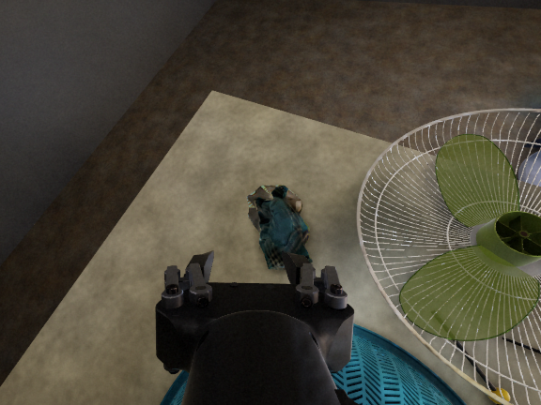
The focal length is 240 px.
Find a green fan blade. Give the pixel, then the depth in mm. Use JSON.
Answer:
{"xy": [495, 295], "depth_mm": 356}

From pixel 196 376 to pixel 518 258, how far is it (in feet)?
1.492

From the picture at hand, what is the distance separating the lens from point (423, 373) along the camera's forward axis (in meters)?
0.350

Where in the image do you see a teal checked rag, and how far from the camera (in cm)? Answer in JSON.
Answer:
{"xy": [277, 218], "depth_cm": 44.1}

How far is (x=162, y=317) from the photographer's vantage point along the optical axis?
0.334ft

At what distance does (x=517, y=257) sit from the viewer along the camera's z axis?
0.363 metres

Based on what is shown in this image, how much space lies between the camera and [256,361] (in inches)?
2.52

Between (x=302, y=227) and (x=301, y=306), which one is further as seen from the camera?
(x=302, y=227)

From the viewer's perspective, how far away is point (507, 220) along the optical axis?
40.5 centimetres

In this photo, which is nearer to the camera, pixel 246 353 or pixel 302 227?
pixel 246 353

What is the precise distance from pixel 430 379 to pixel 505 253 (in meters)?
0.196

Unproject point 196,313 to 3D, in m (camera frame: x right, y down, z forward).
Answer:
(-0.033, 0.049, 0.104)

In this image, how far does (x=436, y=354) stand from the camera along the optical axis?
302mm

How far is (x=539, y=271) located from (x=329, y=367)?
17.58 inches

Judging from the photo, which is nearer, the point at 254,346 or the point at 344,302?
the point at 254,346

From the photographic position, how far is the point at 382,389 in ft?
0.886

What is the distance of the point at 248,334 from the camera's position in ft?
0.246

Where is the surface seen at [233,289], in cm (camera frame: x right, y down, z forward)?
(-2.1, 4.7, 13.0)

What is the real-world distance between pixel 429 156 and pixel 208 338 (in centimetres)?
51.2
